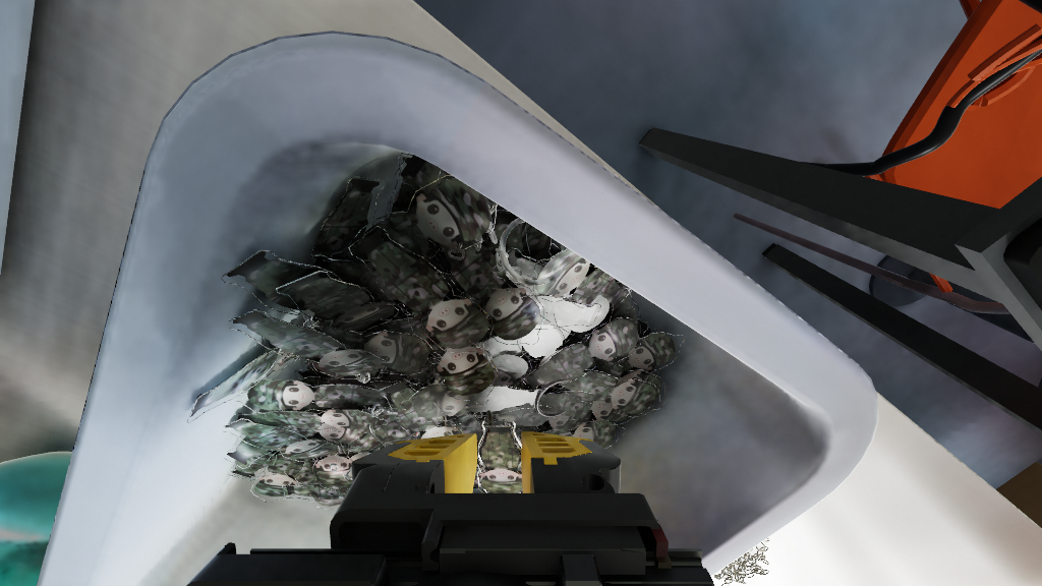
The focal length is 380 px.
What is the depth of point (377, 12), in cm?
14.3
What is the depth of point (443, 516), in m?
0.080
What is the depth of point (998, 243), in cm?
17.7
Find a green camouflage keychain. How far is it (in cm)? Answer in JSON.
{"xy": [494, 456], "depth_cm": 17.0}
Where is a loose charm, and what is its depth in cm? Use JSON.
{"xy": [416, 292], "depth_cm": 13.3}
